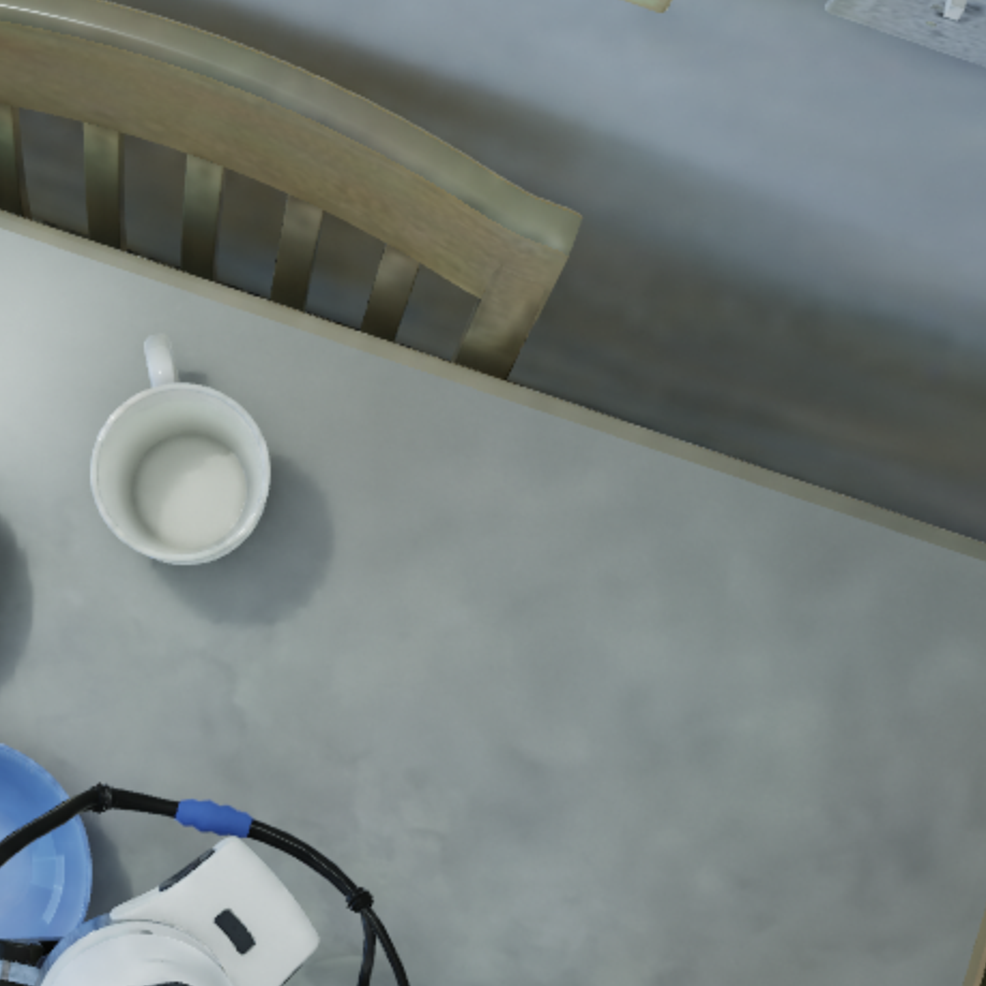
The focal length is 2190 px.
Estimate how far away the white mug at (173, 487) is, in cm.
116.9
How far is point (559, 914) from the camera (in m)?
1.261
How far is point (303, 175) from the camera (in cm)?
122.0
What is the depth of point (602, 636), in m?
1.277
